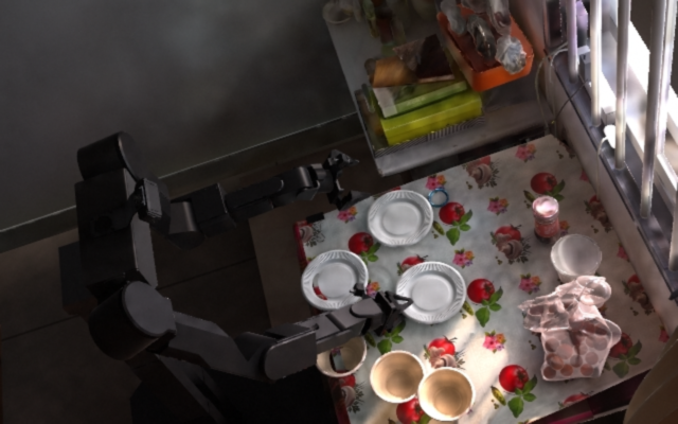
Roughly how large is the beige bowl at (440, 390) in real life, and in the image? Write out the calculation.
Actual size ~ 13.6 cm
Edges: (426, 414), (466, 374)
Size in pixels = sqrt((466 - 426)**2 + (414 - 374)**2) = 57 px
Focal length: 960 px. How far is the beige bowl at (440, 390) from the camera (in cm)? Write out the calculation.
Distance = focal length * actual size / size in pixels = 960 * 13.6 / 57 = 229.1 cm
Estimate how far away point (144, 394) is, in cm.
302.7
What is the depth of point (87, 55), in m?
3.121
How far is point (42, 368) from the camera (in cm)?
347.3
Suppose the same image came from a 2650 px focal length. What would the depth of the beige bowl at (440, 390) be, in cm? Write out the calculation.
Distance = focal length * actual size / size in pixels = 2650 * 13.6 / 57 = 632.3 cm
